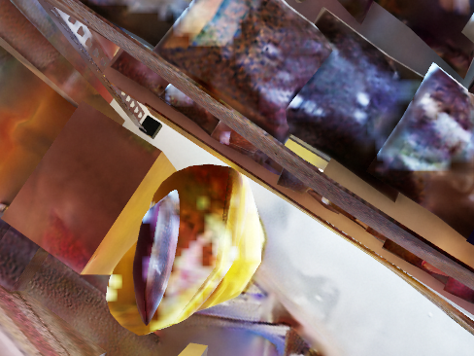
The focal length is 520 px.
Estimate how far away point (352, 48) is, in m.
0.441
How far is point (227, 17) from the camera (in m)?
0.431
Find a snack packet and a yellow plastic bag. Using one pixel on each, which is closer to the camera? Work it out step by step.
Snack packet: at (274, 53), depth ≈ 42.9 cm
Yellow plastic bag: at (220, 219), depth ≈ 78.9 cm
Compare the depths: 42.9 < 78.9
Answer: snack packet
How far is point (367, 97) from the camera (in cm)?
43.6
